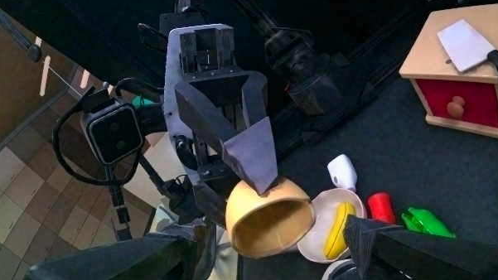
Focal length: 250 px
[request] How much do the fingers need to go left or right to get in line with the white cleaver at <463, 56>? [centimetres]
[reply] Maybe 22.0 centimetres right.
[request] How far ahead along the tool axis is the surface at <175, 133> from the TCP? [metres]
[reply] About 0.097 metres along the axis.
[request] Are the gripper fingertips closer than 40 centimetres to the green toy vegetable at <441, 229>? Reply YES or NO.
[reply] YES
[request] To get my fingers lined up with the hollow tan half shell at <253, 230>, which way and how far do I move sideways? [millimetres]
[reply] My estimate is 11 millimetres left.
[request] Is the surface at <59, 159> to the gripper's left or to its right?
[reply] I'd say left.
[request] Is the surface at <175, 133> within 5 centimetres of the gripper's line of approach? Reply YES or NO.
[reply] NO
